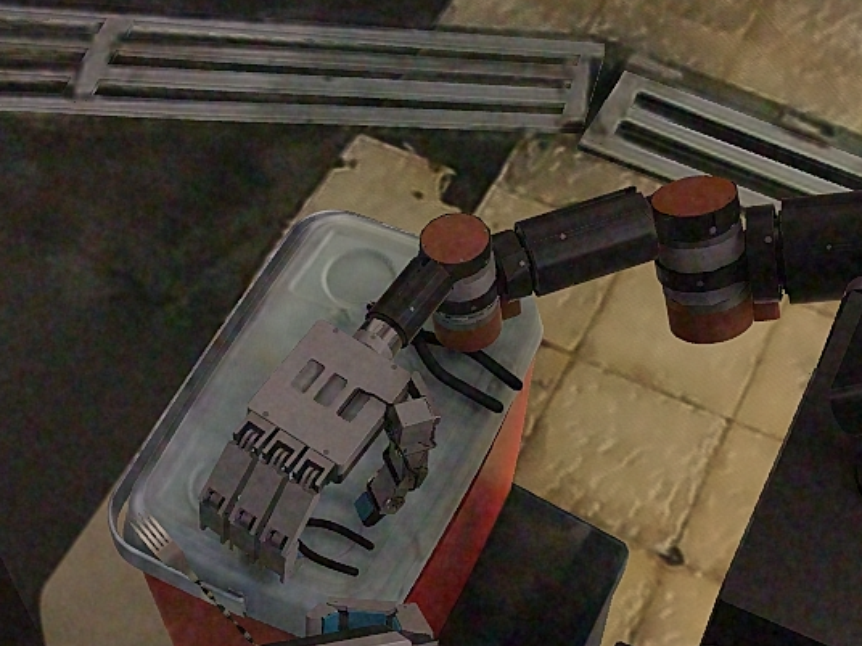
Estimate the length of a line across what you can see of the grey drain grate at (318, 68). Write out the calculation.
True size ≈ 99.5 cm
Endpoints: (83, 57), (596, 83)
Size in the image = √((596 - 83)² + (83 - 57)²) = 514 px
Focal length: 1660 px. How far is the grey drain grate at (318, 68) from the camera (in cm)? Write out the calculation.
Depth = focal length × true size / size in the image = 1660 × 99.5 / 514 = 321.3 cm
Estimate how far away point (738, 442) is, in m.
2.823
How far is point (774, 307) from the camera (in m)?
1.685
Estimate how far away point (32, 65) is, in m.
3.175
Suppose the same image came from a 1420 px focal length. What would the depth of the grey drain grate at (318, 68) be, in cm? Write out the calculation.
Depth = focal length × true size / size in the image = 1420 × 99.5 / 514 = 274.9 cm
